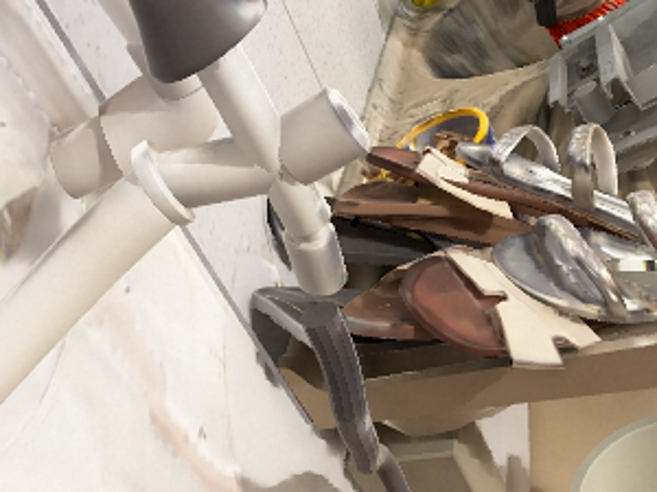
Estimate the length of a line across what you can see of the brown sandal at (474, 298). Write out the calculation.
Actual size ≈ 11.7 cm
Endpoints: (414, 262), (558, 349)
Size in the image = √((558 − 414)² + (349 − 262)²) = 168 px
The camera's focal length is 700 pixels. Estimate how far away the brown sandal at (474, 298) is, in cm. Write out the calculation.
Depth = focal length × actual size ÷ size in the image = 700 × 11.7 ÷ 168 = 48.7 cm
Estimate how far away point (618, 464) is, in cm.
106.2
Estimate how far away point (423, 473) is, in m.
0.640
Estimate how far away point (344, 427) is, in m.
0.368
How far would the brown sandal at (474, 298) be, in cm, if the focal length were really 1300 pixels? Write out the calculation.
Depth = focal length × actual size ÷ size in the image = 1300 × 11.7 ÷ 168 = 90.5 cm
